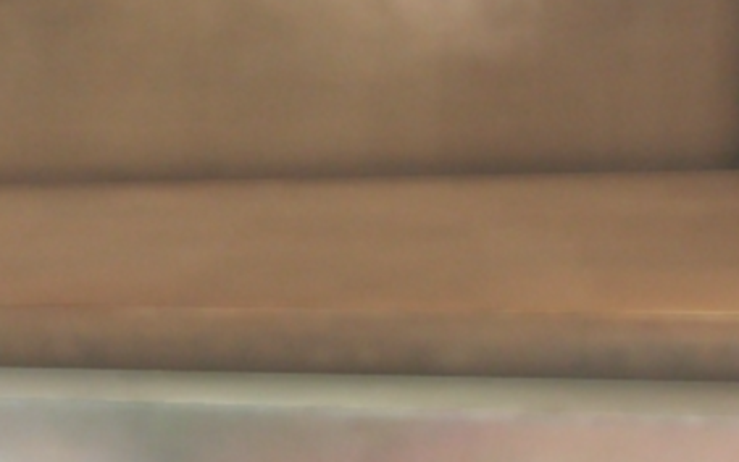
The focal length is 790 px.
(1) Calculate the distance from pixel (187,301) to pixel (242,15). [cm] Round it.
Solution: I get 11 centimetres.
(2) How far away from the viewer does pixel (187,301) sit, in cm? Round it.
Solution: Close to 12 centimetres.
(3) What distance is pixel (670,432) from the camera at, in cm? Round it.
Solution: Roughly 10 centimetres.
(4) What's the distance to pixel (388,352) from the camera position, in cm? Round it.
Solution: 12 centimetres or so.
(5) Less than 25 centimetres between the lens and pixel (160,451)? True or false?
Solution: true
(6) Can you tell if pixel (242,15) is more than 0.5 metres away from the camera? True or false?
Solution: false
